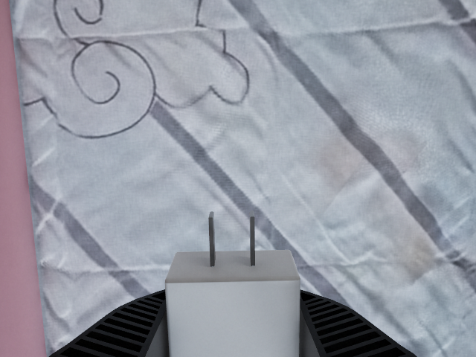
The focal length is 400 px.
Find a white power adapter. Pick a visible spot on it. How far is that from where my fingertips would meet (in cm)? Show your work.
Where the fingertips would meet: at (234, 323), depth ≈ 12.9 cm
White power adapter: at (223, 309), depth ≈ 10.8 cm
Forward = object depth − fingertip depth = 10.8 − 12.9 = -2.1 cm
Right of the fingertips ≈ -0.3 cm
Down from the fingertips ≈ -1.2 cm
Total distance = √(forward² + right² + down²) = √((-2.1)² + (-0.3)² + (-1.2)²) = 2.4 cm
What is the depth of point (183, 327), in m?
0.109
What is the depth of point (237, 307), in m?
0.108
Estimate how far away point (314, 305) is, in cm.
11.4
